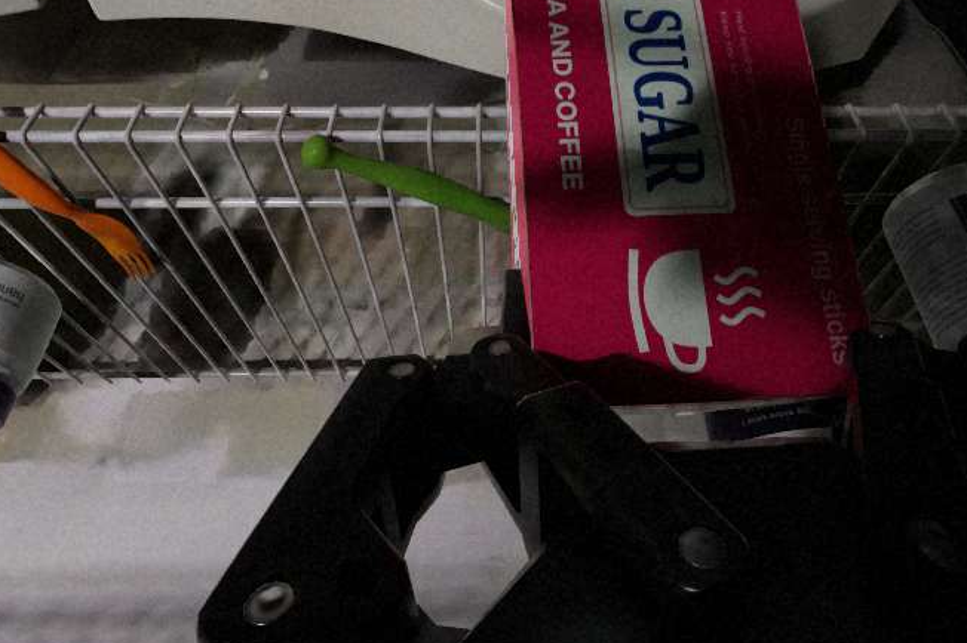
left or right from the jaws to the white jar at x=15, y=319:
left
the green utensil at x=402, y=181 side relative to gripper (left/right):
left
Cam view up-or-down from the tool axis for the white jar at x=15, y=319:
down
the white jar at x=15, y=319 forward offset from the jaw tips along the gripper's pointing direction (centimeters):
19.3
